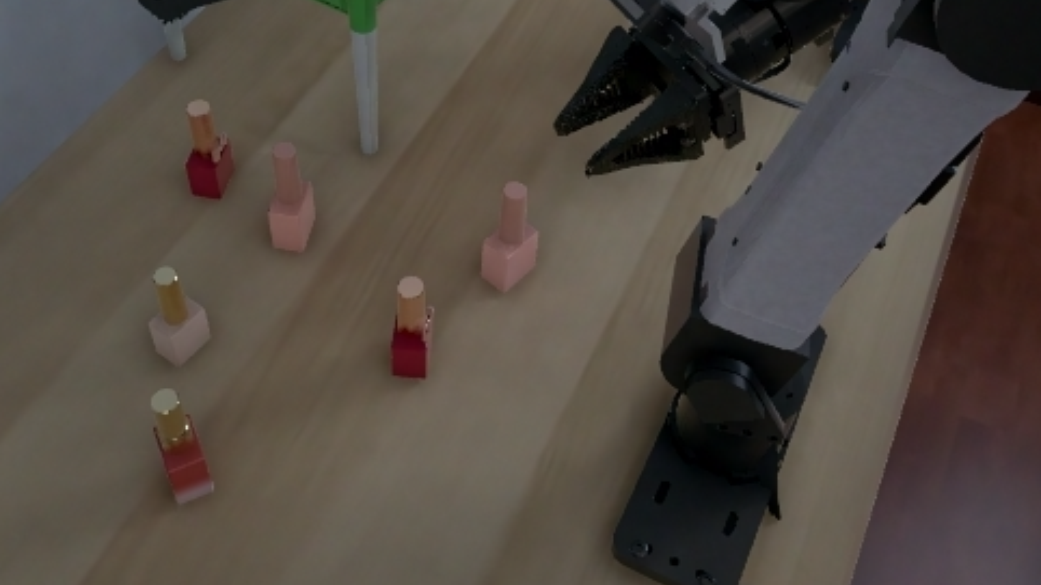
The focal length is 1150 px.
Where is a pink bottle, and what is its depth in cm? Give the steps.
Pixel: (504, 275)
Edges: (484, 278), (533, 228)
Span in pixels = √((533 − 484)² + (278 − 228)²) = 70 px
Real span ≈ 4.9 cm
Depth = focal length × real span ÷ span in pixels = 1150 × 4.9 ÷ 70 = 80.5 cm
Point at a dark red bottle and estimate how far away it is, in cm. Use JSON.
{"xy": [417, 352], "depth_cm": 69.2}
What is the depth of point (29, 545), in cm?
63.8
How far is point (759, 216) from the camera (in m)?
0.516
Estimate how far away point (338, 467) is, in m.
0.674
